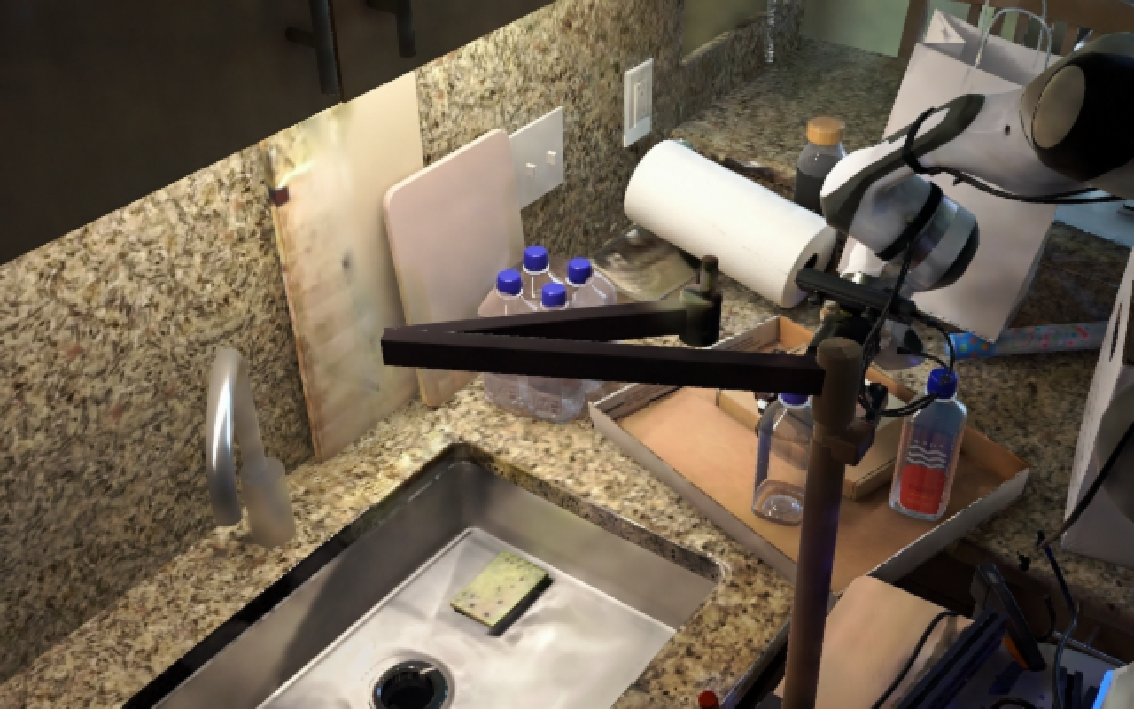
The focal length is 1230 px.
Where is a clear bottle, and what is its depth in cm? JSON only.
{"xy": [943, 417], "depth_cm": 129.4}
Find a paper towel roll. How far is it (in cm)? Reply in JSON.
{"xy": [757, 234], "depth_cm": 166.2}
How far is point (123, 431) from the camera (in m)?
1.221
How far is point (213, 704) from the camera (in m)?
1.286
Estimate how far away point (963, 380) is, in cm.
158.7
